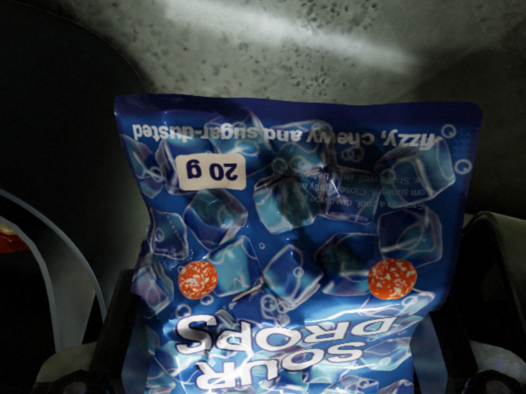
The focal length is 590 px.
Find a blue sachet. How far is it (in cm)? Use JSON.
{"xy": [333, 242], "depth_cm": 12.8}
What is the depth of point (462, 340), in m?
0.13
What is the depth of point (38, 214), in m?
0.25
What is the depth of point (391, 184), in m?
0.12
